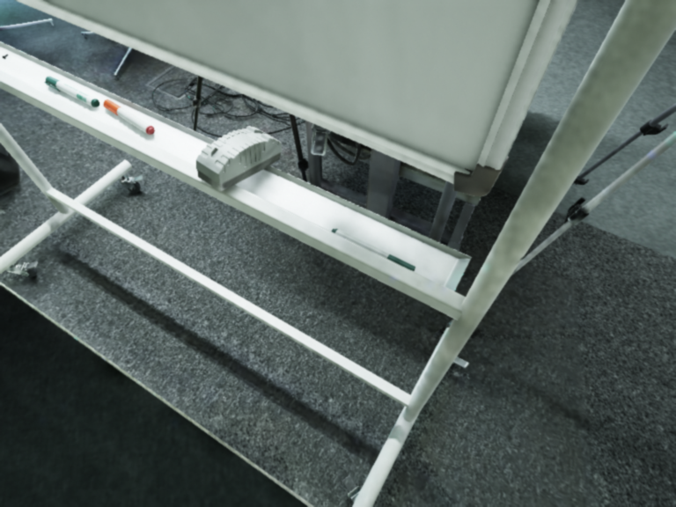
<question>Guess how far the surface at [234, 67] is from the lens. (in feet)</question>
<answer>1.5</answer>
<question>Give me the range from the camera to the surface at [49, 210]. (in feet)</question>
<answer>5.0</answer>
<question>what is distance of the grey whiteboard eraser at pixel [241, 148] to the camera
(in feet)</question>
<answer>2.1</answer>
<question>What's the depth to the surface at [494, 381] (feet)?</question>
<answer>3.9</answer>
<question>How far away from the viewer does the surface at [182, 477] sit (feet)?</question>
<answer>3.4</answer>
